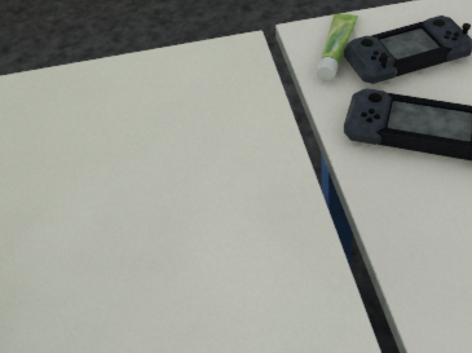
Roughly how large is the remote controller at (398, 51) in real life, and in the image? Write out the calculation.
Actual span ≈ 17.7 cm
Edges: (350, 65), (468, 33)
Span in pixels = sqrt((468 - 350)^2 + (65 - 33)^2) = 122 px
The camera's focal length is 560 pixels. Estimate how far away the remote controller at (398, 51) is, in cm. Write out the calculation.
Depth = focal length * actual span / span in pixels = 560 * 17.7 / 122 = 81.2 cm
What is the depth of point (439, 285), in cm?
57.3
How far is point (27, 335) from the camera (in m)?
0.552
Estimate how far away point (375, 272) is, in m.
0.586
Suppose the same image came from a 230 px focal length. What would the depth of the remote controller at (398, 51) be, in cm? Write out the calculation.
Depth = focal length * actual span / span in pixels = 230 * 17.7 / 122 = 33.4 cm
